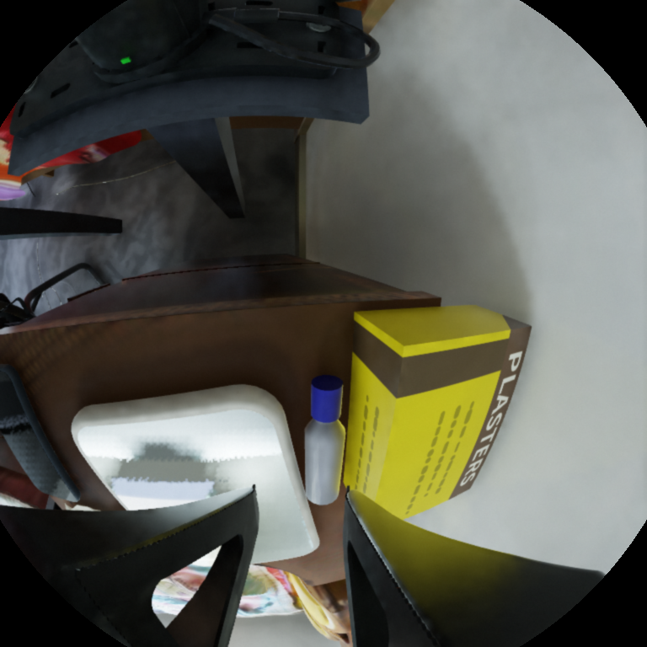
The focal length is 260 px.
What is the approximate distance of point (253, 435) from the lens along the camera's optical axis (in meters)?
0.14

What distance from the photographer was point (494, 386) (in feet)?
0.42

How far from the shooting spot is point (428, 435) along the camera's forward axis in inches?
4.83

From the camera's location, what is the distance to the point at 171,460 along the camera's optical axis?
0.418ft

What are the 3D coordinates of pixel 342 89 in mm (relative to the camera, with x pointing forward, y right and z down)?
(97, 10, -121)

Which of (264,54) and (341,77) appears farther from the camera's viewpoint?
(341,77)

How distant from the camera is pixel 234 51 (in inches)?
2.72

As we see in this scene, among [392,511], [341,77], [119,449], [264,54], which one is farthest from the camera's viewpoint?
[392,511]

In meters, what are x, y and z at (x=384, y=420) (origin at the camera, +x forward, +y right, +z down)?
(0.119, 0.030, 0.047)

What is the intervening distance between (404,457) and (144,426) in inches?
5.79

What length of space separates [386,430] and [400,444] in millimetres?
13

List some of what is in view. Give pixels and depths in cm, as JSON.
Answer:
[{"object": "yellow box", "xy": [466, 367], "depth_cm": 11.5}, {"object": "small bottle", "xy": [330, 441], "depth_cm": 14.3}]

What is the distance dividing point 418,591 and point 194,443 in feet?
0.48

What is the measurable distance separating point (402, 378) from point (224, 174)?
307 mm

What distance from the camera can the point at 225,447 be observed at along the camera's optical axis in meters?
0.13

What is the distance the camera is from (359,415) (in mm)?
152

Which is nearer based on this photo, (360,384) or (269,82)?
(269,82)

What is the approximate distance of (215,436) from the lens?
13.0cm
